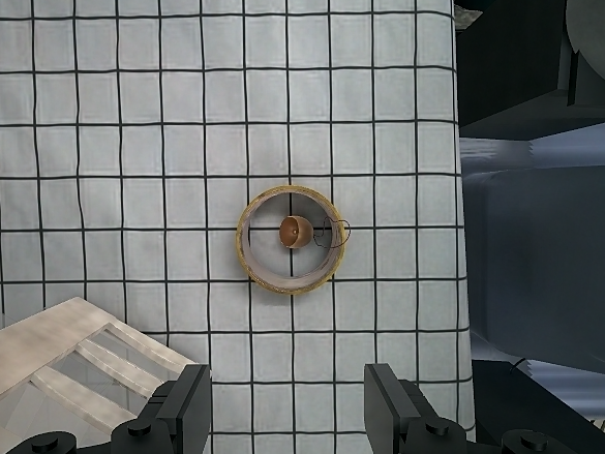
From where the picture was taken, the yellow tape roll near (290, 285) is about 0.389 meters away.
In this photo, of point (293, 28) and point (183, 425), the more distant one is point (293, 28).
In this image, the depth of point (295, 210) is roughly 0.431 meters.
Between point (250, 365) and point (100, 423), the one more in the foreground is point (100, 423).
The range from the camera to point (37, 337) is 0.330 meters.
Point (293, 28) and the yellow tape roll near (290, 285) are 0.230 meters apart.
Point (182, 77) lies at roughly 0.420 meters from the camera.
